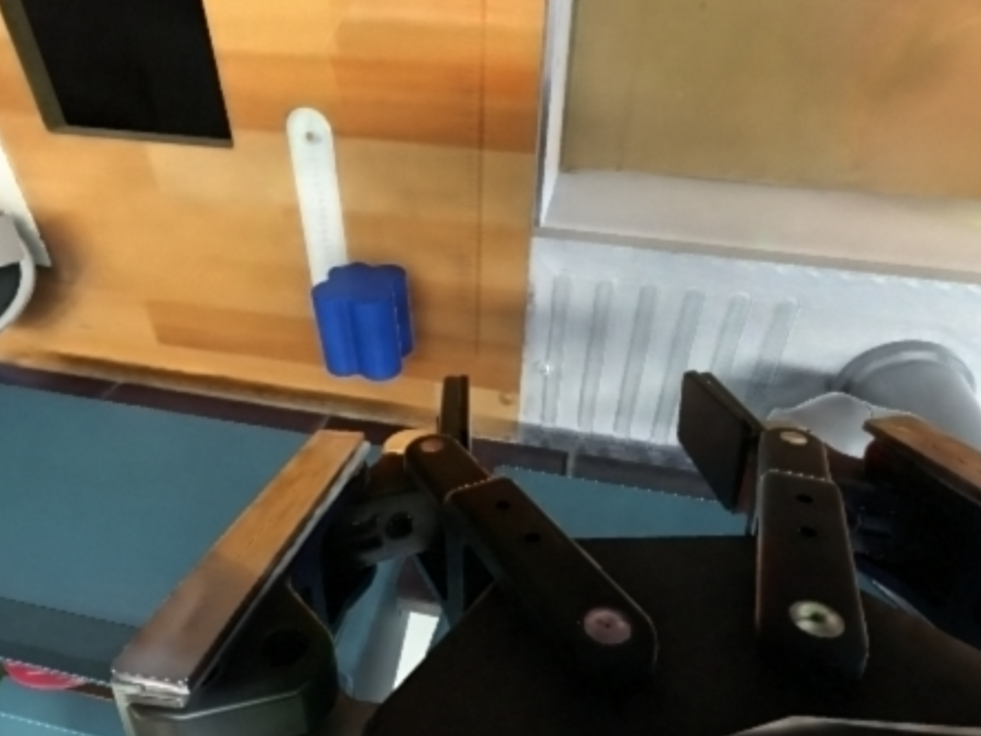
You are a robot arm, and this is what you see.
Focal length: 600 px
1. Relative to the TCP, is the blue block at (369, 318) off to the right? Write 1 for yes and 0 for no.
0
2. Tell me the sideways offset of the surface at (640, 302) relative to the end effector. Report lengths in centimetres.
4.4 centimetres right
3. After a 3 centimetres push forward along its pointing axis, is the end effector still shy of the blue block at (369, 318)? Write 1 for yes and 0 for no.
1
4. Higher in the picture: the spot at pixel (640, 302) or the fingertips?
the spot at pixel (640, 302)
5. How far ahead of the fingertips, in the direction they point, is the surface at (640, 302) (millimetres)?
92 millimetres
